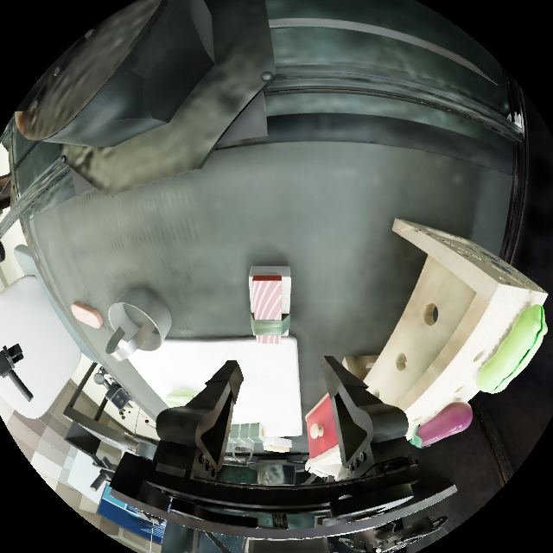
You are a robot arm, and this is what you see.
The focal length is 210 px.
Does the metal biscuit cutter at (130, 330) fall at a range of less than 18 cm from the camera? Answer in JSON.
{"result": false}
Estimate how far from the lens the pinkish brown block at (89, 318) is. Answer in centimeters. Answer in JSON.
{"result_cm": 23.2}
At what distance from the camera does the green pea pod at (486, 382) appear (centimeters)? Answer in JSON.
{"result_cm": 9.1}
